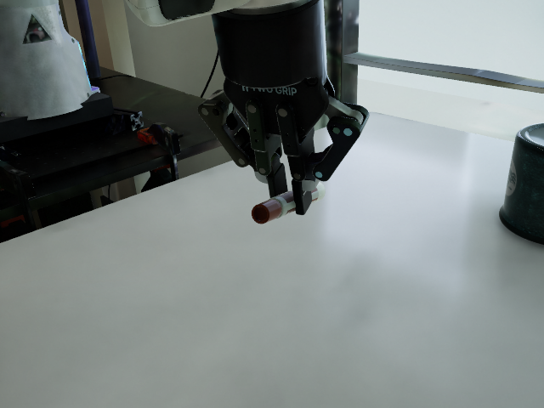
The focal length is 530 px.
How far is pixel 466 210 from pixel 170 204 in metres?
0.341

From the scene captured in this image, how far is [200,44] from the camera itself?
1.515 metres

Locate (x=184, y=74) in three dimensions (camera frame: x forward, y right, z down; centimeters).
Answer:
(162.6, -26.7, -39.8)

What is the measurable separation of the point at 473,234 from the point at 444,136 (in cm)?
29.8

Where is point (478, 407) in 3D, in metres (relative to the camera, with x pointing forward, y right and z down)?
(0.345, 0.134, 0.132)

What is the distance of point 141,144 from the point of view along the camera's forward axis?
2.452 feet

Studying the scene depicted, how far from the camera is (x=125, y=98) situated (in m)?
0.993

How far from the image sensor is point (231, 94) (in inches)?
15.43

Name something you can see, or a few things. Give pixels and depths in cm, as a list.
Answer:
- marker [286,203]: 41.9 cm

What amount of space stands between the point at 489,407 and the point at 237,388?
167 millimetres

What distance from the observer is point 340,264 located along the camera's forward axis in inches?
19.78

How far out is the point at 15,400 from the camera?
1.212 ft

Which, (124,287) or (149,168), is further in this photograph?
(149,168)

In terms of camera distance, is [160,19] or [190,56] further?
[190,56]

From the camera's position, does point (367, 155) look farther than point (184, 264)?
Yes

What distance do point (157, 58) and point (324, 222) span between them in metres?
1.307

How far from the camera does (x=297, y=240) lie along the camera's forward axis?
0.547m

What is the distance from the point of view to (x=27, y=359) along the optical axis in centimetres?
40.6
